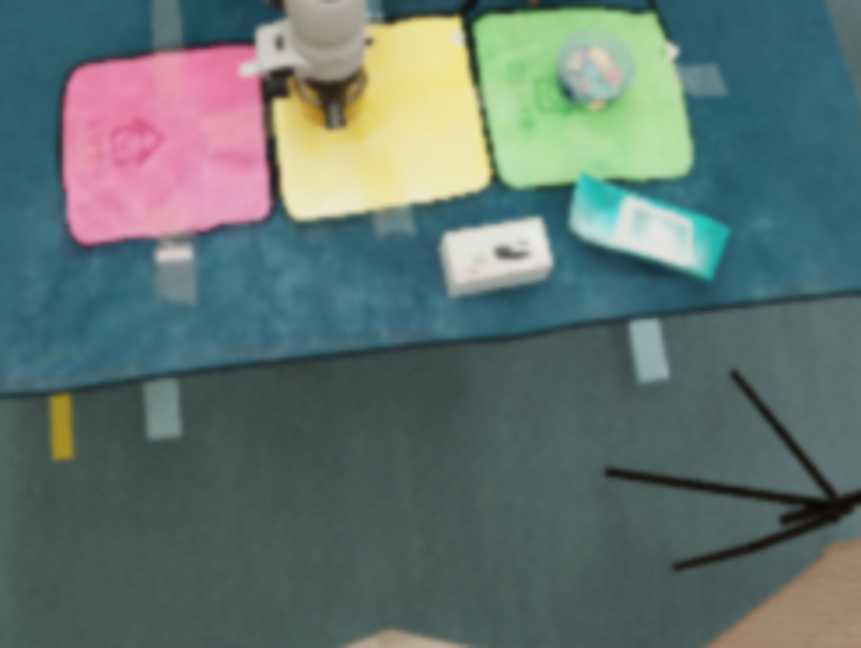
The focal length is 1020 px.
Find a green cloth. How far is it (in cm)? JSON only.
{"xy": [540, 155], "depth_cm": 136.6}
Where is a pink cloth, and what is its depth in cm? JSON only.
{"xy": [152, 134], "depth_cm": 135.4}
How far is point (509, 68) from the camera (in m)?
1.396
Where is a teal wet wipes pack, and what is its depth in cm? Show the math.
Position in the image: (596, 218)
Edges: (574, 203), (720, 255)
Span in the image = sqrt((720 - 574)^2 + (255 - 203)^2) = 155 px
Actual span ≈ 20.9 cm
Distance from the camera = focal length * actual span / span in the image = 1020 * 20.9 / 155 = 137.5 cm
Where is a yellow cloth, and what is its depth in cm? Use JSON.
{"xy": [411, 96], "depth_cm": 138.0}
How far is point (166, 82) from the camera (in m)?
1.373
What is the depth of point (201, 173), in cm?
134.2
